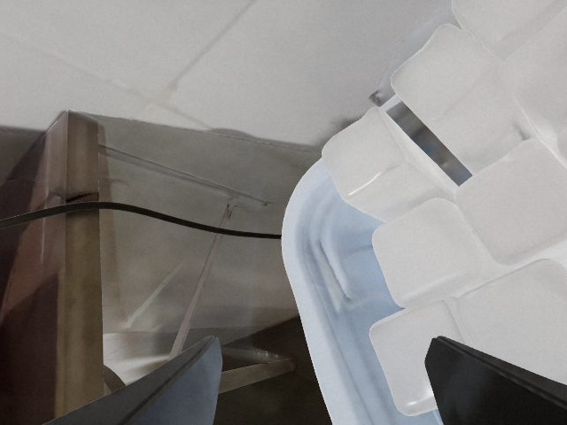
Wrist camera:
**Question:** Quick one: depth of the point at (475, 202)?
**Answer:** around 16.0 centimeters

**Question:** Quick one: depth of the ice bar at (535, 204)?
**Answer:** around 14.7 centimeters

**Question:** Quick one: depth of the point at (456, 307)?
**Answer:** around 15.5 centimeters

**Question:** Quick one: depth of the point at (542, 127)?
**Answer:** around 17.6 centimeters

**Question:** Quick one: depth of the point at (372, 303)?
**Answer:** around 27.7 centimeters

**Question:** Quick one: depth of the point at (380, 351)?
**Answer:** around 17.1 centimeters

